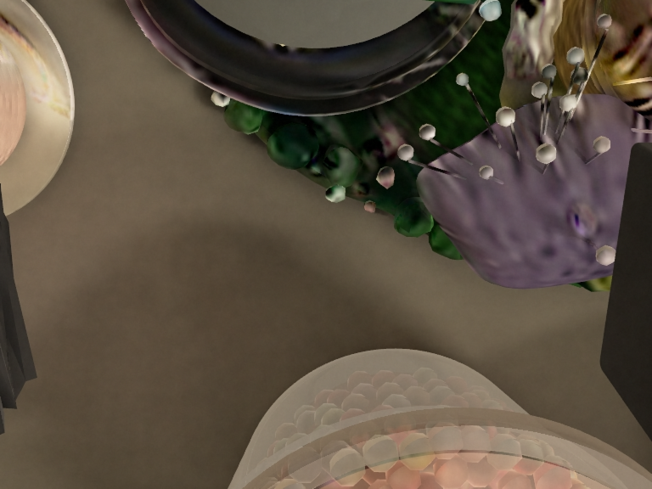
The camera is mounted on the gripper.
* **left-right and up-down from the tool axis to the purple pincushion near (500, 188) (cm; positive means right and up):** [3.7, -1.1]
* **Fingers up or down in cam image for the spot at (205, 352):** down
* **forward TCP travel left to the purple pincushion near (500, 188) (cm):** 6.5
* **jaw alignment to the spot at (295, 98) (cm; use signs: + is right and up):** [-0.4, 0.2]
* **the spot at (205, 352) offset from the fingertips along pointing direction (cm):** 9.9
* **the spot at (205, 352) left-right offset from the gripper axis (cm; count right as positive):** -3.0
